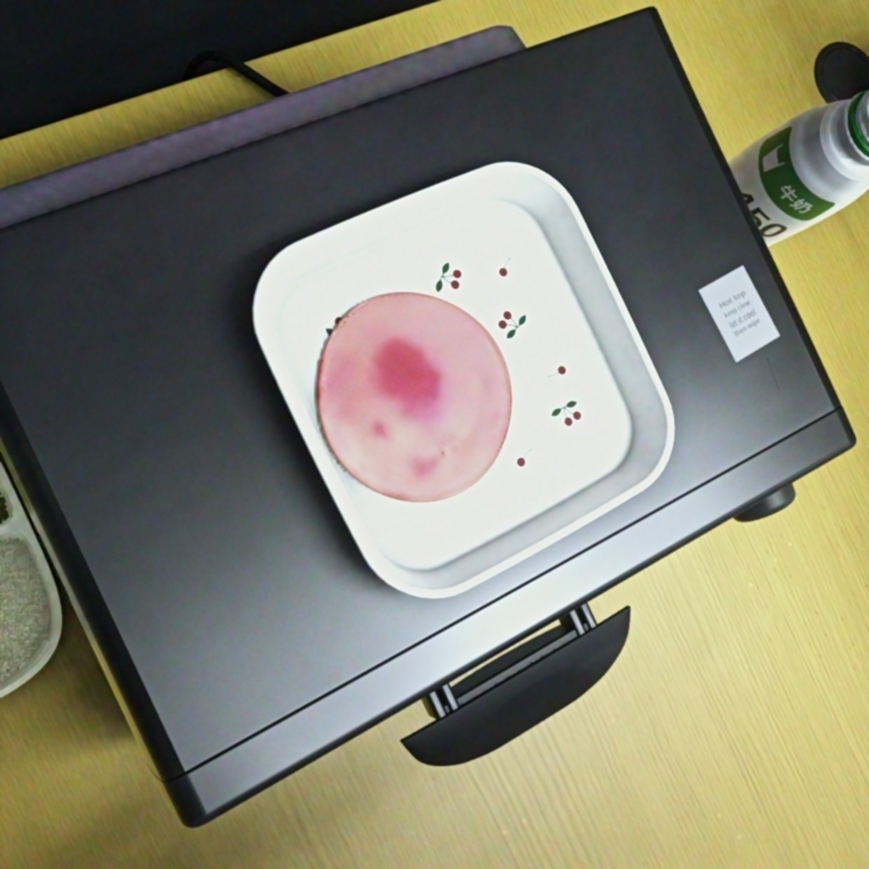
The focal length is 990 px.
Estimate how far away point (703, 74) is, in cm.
71.0
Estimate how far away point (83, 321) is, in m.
0.37
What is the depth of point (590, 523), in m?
0.42
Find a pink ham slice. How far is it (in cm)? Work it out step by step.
Pixel: (378, 369)
Opposite edges: (414, 292), (414, 502)
Span in pixels = 502 - 292 = 210 px
Actual span ≈ 8.4 cm
Distance from the camera = focal length · actual span / span in pixels = 990 · 8.4 / 210 = 39.6 cm
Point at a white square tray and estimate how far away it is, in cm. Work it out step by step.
Pixel: (494, 254)
Opposite edges: (383, 204), (547, 545)
Span in pixels = √((547 - 383)² + (545 - 204)²) = 378 px
Actual span ≈ 14.9 cm
Distance from the camera = focal length · actual span / span in pixels = 990 · 14.9 / 378 = 39.0 cm
